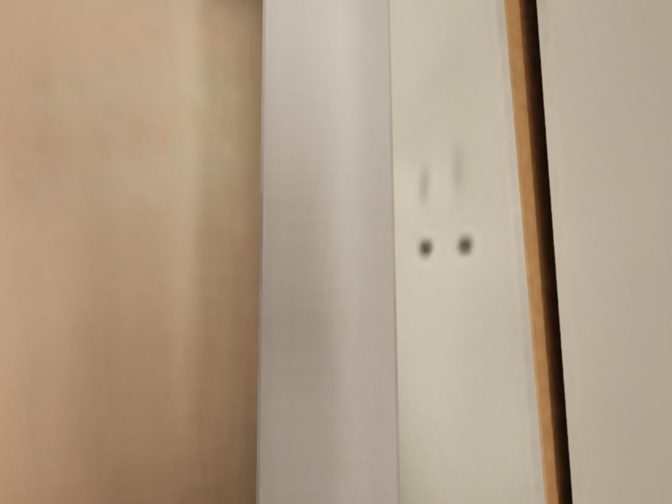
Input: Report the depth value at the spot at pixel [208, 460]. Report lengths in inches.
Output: 8.4
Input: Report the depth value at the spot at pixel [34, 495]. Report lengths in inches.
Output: 7.2
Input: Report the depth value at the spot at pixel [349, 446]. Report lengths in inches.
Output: 3.8
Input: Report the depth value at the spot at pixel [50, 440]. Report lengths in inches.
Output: 7.4
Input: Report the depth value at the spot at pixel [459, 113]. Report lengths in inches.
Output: 8.0
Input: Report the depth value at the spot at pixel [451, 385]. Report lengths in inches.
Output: 7.6
